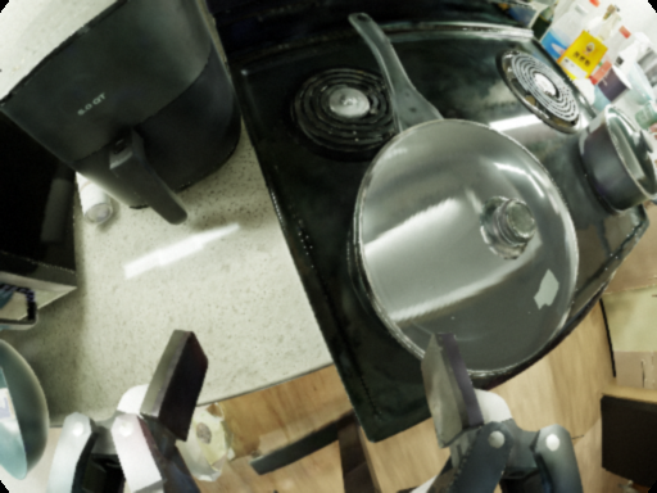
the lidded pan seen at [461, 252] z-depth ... 21 cm.
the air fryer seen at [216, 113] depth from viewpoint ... 31 cm.
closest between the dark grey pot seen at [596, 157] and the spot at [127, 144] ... The spot at [127, 144].
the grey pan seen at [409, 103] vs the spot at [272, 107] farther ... The spot at [272, 107].
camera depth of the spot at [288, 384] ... 110 cm.
